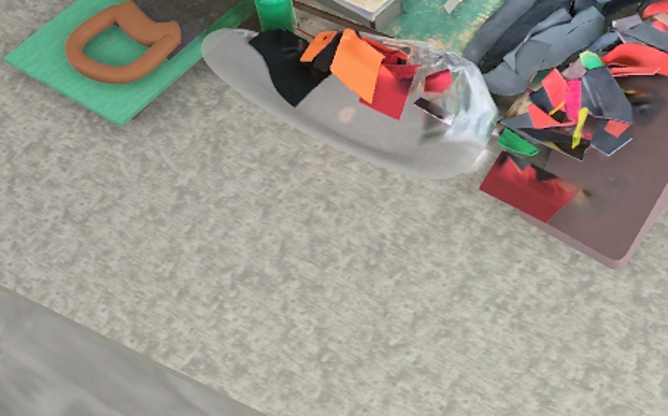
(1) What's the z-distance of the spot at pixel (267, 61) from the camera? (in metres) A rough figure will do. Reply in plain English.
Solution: The camera is separated from the spot at pixel (267, 61) by 2.5 metres.
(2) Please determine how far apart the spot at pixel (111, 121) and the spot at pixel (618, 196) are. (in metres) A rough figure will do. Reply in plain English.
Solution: distance from the spot at pixel (111, 121) to the spot at pixel (618, 196) is roughly 0.7 metres
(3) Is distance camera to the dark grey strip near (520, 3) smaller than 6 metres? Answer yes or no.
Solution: yes
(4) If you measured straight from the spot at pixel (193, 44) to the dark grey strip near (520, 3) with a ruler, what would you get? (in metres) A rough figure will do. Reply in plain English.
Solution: From the spot at pixel (193, 44) to the dark grey strip near (520, 3) it is 0.5 metres.
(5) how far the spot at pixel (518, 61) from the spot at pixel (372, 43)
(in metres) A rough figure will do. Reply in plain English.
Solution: The distance of the spot at pixel (518, 61) from the spot at pixel (372, 43) is about 0.2 metres.
